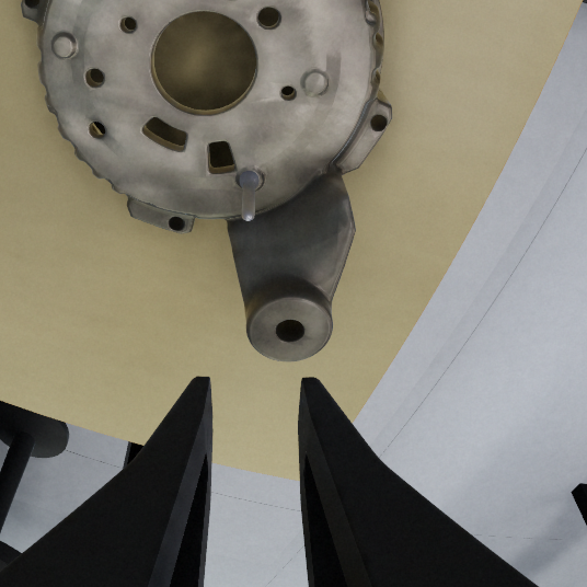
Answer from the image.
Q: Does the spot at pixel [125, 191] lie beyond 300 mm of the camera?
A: no
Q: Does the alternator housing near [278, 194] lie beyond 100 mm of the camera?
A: yes
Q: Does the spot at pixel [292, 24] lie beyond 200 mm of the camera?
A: no
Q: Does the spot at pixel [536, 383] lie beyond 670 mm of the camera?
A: yes
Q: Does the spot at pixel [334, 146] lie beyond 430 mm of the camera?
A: no
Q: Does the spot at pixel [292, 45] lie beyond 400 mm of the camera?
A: no
